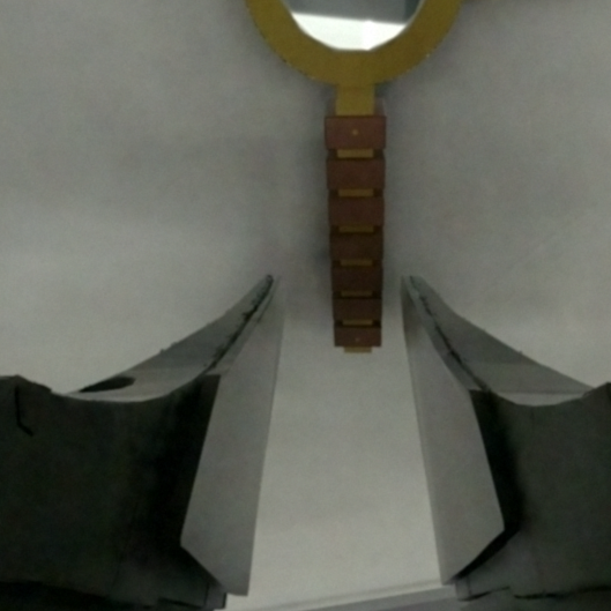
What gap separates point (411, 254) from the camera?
0.16 meters

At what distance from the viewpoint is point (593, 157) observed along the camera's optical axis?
0.15 m

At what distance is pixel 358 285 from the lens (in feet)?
0.48

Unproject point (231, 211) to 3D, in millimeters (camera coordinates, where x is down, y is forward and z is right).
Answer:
(-29, 147, -21)

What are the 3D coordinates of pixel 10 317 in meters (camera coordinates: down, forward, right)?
(0.001, 0.163, -0.087)

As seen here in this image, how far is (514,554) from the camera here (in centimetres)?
6.7

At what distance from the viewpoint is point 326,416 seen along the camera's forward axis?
207 mm

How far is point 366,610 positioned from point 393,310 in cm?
21.4

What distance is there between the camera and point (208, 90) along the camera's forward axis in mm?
124

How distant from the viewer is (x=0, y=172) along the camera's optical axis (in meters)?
0.13

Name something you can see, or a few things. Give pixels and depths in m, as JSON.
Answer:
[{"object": "lorgnette", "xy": [355, 118], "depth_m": 0.115}]

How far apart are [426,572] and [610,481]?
288 millimetres

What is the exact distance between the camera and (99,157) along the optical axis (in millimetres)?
133
